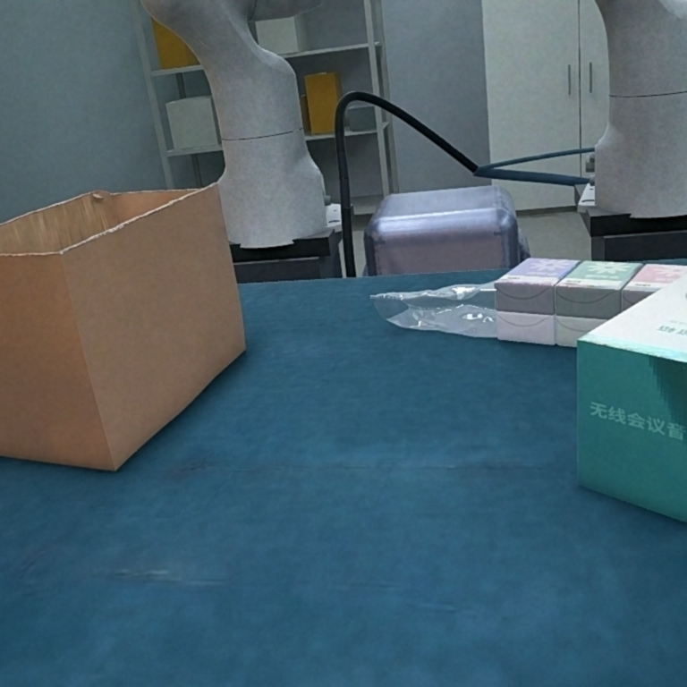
the cardboard box at (125,338) minus the spot at (620,376) depth (metres) = 0.142
true distance the spot at (76,332) to the cardboard box at (125,338) (metres) = 0.053
camera range to the spot at (112,411) (metres) = 0.546
depth reading for the spot at (76,332) (metres) = 0.511
the spot at (340,236) depth (metres) = 1.108
